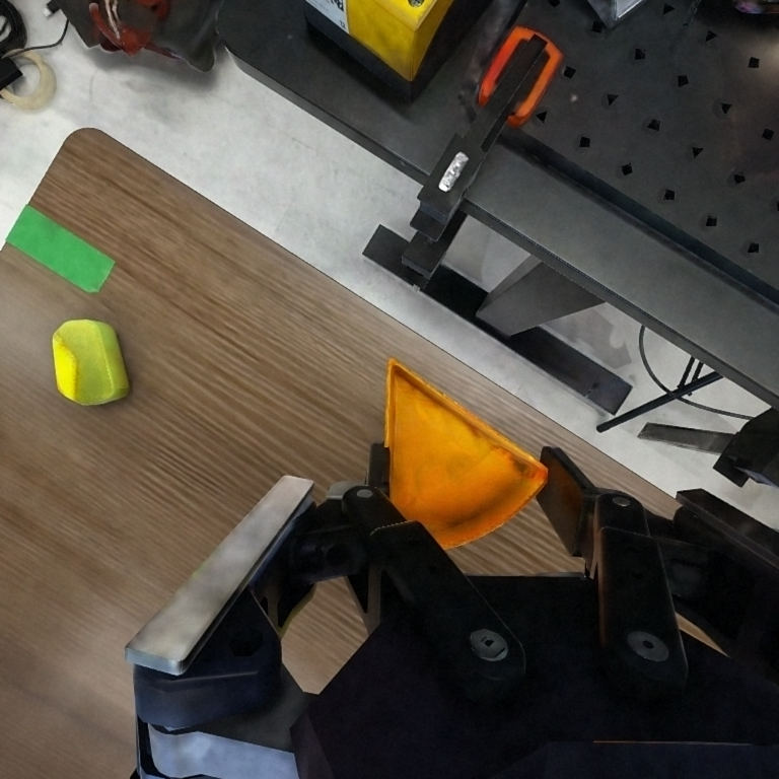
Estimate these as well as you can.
Taken left-right from the claw, the bar clamp at pixel 525,54 is located 4 cm right.
To line the gripper up with the bar clamp at pixel 525,54 in its own frame, it must move 17 cm up.
The camera sees the bar clamp at pixel 525,54 at a depth of 21 cm.
